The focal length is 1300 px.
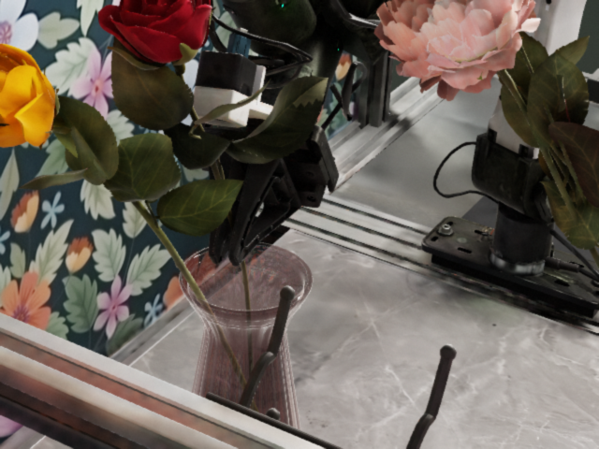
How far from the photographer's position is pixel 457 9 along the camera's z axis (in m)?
0.68

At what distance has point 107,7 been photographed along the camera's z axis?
2.546ft

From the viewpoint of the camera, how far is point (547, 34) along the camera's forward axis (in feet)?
3.86

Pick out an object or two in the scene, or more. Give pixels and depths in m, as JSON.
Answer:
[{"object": "pink peony spray", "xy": [451, 58], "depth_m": 0.701}]

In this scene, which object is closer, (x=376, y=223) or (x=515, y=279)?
(x=515, y=279)

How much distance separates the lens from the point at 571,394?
3.942 feet

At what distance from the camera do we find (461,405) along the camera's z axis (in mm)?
1181

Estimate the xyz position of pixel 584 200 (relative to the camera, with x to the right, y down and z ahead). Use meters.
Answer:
(0.161, -0.014, 0.735)

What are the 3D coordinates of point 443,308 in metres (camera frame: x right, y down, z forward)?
(0.146, 0.085, 1.313)

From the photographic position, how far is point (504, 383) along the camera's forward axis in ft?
3.98

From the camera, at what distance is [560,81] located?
2.319 feet

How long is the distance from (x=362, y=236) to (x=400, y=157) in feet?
0.68

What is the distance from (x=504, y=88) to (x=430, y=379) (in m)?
0.51

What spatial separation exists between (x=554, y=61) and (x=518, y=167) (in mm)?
537

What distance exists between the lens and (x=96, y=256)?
48.90 inches

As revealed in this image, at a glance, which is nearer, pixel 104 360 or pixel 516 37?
pixel 104 360

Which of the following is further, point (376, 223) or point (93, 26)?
point (376, 223)

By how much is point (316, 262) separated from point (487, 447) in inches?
12.72
